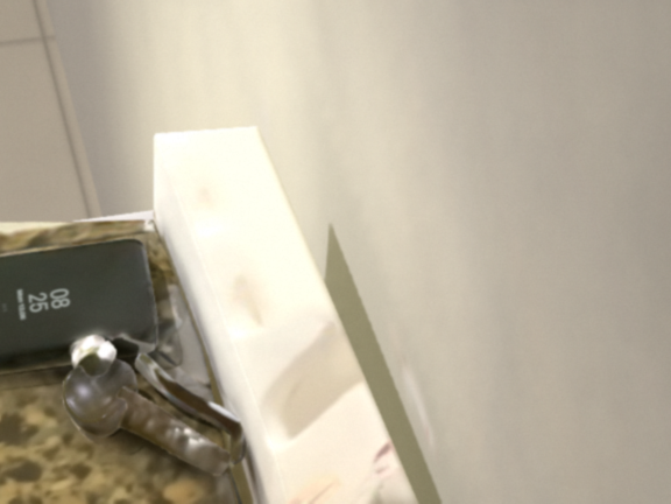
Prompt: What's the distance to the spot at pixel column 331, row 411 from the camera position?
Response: 3.8 feet

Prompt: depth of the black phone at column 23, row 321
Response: 4.1 feet

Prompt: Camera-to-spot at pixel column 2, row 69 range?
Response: 8.5 feet

